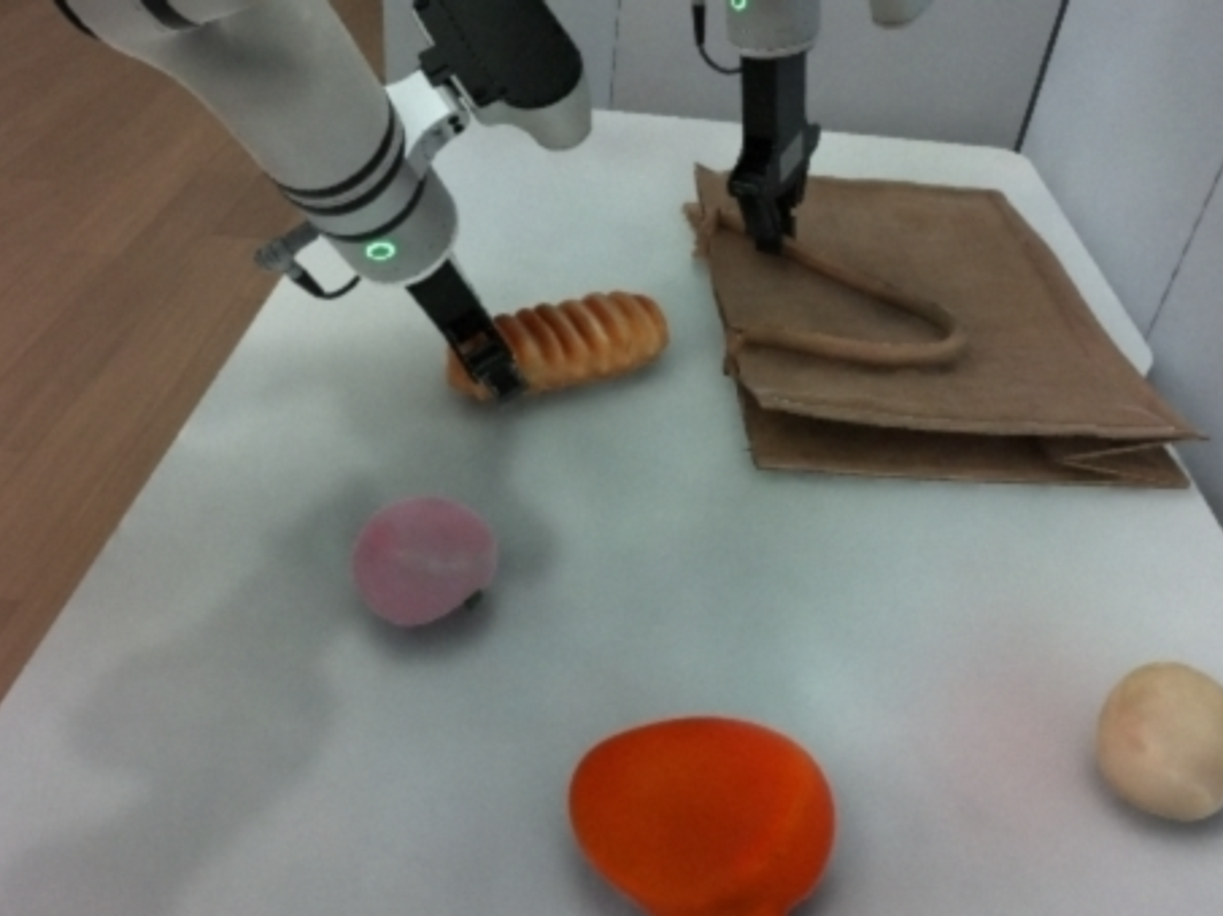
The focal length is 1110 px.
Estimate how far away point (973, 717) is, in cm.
48.7
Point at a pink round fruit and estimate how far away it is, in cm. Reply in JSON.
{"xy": [403, 552], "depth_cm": 47.3}
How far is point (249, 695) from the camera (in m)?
0.469
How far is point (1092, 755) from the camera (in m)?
0.474
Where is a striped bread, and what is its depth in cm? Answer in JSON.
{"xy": [592, 322], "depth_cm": 67.2}
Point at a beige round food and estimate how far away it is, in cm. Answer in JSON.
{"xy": [1148, 747], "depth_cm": 43.4}
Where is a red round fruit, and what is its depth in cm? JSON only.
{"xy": [727, 847], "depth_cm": 37.3}
